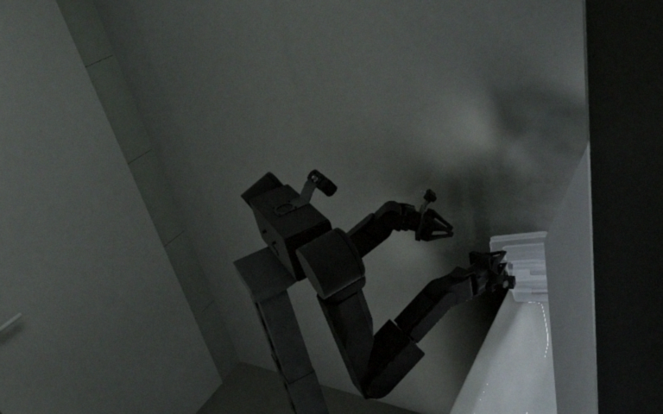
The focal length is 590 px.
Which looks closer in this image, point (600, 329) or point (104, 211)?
point (600, 329)

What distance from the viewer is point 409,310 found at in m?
1.474

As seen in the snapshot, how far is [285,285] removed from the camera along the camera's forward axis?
1387 millimetres

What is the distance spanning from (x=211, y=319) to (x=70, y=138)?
1102 mm

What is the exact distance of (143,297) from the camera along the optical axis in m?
2.457

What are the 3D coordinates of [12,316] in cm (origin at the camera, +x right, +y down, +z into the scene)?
(-107.8, 37.2, 200.1)

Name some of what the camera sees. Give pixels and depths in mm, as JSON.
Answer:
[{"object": "clear container", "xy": [545, 295], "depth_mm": 1647}]

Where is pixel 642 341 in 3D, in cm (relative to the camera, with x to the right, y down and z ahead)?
(42.3, 18.4, 80.6)

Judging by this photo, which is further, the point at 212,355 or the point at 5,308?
the point at 212,355

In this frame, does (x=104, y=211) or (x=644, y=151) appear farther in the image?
(x=104, y=211)

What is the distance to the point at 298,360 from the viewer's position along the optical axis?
149.5 cm

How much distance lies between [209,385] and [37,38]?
5.553 ft

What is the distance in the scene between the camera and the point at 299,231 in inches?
51.00

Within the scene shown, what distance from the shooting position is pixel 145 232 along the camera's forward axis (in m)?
2.441

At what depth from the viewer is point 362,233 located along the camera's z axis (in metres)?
1.696

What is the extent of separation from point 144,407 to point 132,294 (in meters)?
0.501

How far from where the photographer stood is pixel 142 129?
2404mm

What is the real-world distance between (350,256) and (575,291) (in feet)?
1.847
